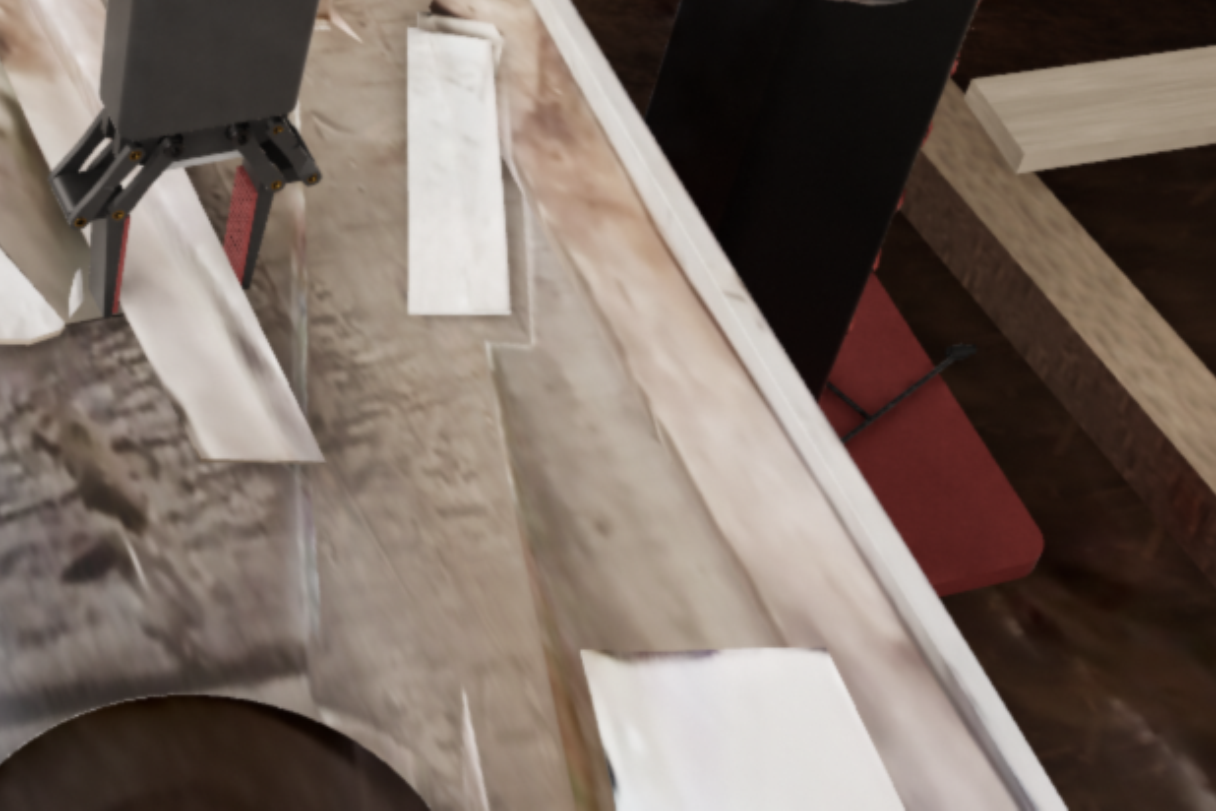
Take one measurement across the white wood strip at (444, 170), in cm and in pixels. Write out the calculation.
True size ~ 5.1 cm
Opposite edges: (409, 171), (501, 170)
Size in pixels = sqrt((501 - 409)**2 + (171 - 170)**2) = 92 px
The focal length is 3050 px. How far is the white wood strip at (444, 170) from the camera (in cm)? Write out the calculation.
Distance = focal length * true size / size in pixels = 3050 * 5.1 / 92 = 169.1 cm
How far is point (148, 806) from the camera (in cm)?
133.3
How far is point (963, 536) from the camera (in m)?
2.512
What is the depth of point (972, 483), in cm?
255.6
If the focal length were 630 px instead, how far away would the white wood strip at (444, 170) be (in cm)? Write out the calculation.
Distance = focal length * true size / size in pixels = 630 * 5.1 / 92 = 34.9 cm
